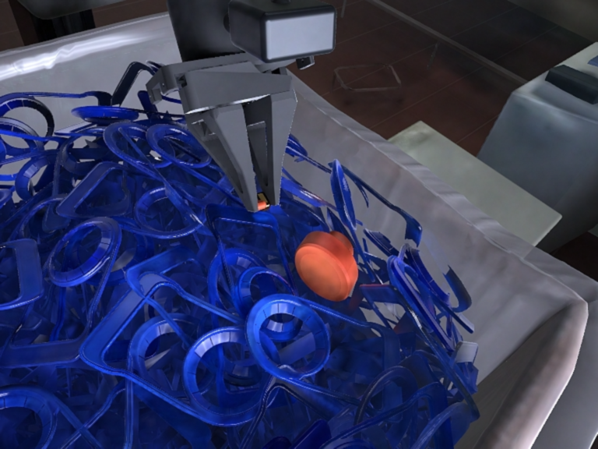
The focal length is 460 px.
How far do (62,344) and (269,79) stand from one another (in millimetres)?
213

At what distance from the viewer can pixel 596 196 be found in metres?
1.369

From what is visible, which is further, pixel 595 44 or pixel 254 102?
pixel 595 44

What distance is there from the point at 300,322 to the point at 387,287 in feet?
0.264

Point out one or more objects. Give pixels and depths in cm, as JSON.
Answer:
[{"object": "orange knob", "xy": [332, 256], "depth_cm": 35.3}, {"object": "blue curved band", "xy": [66, 163], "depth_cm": 41.7}]

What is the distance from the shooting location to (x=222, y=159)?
32.6cm

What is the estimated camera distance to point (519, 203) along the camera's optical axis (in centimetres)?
74.2

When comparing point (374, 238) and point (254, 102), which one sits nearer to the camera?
point (254, 102)

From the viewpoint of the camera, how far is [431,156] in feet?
2.597

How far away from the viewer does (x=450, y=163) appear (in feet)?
2.578

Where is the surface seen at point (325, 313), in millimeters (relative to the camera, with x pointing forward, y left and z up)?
(447, -26, -87)

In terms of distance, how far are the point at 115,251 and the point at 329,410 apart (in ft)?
0.601

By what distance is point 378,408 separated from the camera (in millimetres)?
326

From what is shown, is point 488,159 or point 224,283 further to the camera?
point 488,159

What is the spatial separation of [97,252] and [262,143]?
0.141m

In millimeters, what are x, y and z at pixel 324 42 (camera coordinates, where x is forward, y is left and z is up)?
(225, -13, 90)

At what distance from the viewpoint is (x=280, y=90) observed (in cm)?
29.2

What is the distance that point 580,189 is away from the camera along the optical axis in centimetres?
119.6
